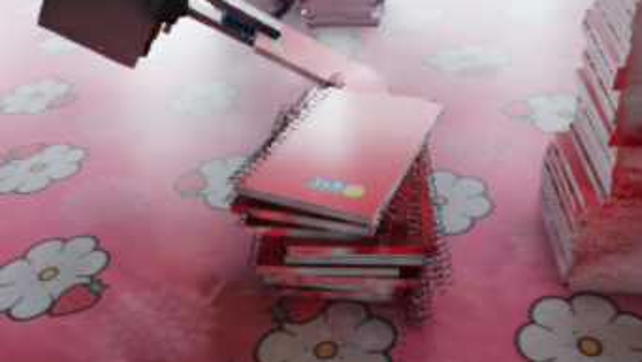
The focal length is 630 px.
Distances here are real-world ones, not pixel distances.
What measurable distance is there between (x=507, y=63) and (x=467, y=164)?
19.5 cm

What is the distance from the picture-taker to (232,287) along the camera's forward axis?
1.235 ft

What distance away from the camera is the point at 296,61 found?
506 millimetres

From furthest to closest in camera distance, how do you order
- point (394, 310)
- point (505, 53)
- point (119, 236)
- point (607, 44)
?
1. point (505, 53)
2. point (119, 236)
3. point (394, 310)
4. point (607, 44)

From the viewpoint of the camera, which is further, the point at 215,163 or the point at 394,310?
the point at 215,163

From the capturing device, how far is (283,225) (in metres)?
0.348

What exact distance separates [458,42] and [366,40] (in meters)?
0.097

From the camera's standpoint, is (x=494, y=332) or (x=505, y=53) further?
(x=505, y=53)

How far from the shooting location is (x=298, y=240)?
0.346 meters

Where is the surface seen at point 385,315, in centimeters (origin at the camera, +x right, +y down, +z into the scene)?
(3.5, 7.5, 35.4)

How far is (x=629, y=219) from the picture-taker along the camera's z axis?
340 mm

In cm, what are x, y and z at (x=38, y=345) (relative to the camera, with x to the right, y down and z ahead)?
(-15.9, 9.2, 34.0)

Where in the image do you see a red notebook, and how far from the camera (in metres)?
(324,148), 0.369 metres

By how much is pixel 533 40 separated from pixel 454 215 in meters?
0.326

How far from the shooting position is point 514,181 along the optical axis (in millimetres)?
461

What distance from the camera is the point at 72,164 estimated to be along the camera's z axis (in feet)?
1.652

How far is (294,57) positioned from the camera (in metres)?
0.510

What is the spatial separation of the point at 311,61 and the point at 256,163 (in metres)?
0.192
